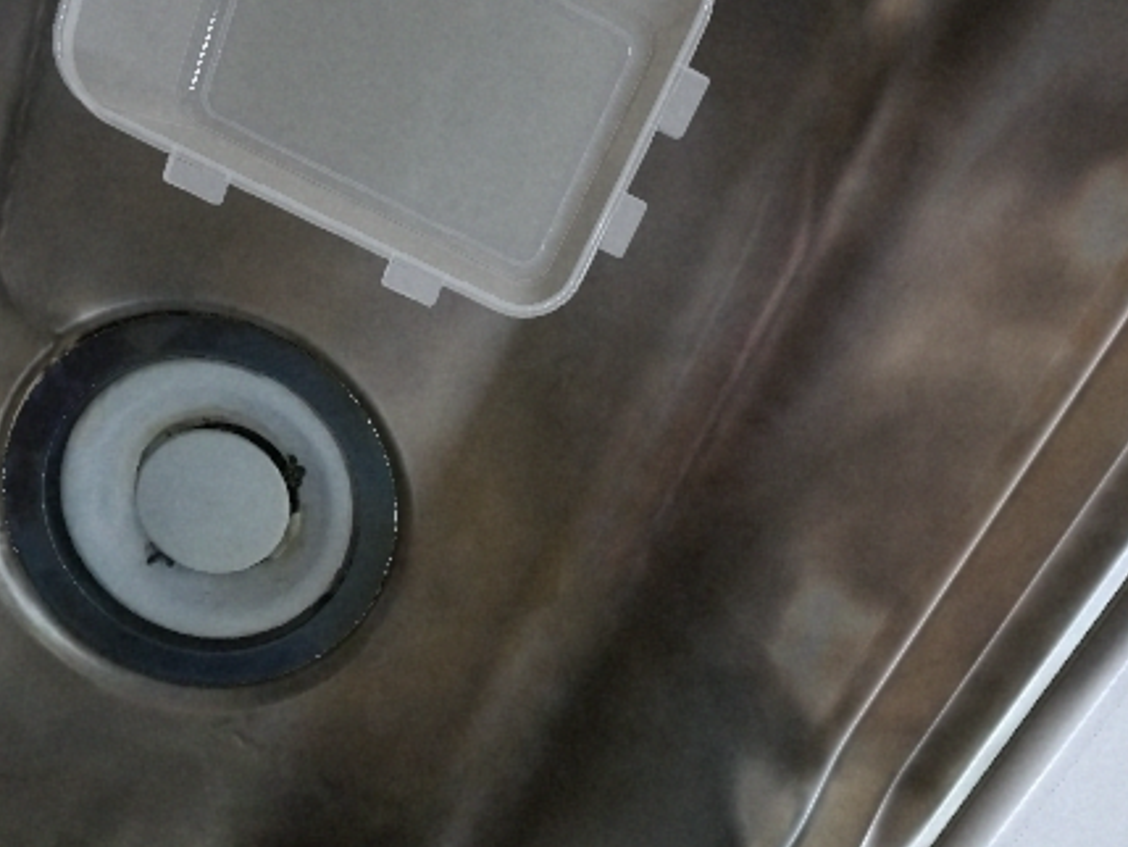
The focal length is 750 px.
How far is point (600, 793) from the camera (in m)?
0.261
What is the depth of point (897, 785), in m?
0.162
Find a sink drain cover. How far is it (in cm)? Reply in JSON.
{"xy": [182, 548], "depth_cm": 37.2}
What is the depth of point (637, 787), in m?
0.238
